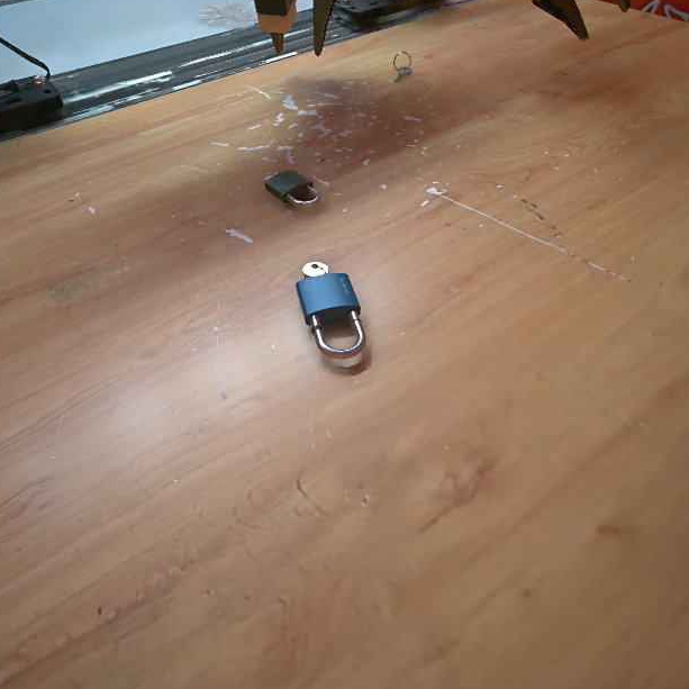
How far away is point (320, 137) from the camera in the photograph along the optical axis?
20.94 inches

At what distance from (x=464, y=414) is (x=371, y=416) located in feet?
0.175

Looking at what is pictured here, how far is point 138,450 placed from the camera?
28.9 centimetres

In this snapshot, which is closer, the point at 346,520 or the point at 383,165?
the point at 346,520

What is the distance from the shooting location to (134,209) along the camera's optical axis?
17.62 inches

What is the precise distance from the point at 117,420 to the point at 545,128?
19.08 inches

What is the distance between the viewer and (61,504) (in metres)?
0.267

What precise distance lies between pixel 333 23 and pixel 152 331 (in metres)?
0.630

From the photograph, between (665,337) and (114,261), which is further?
(114,261)

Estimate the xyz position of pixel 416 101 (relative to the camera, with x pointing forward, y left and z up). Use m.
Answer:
(0.585, -0.078, 0.266)

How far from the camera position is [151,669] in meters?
0.218

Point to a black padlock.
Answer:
(284, 181)

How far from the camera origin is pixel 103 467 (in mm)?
281

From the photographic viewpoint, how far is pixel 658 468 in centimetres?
28.5

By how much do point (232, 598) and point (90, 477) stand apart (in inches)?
4.09

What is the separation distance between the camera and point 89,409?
30.7cm

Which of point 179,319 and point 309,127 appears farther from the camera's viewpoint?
point 309,127

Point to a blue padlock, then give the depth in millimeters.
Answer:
(335, 289), 355 millimeters

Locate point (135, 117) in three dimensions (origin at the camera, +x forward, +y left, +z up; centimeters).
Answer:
(56.7, 22.9, 24.8)
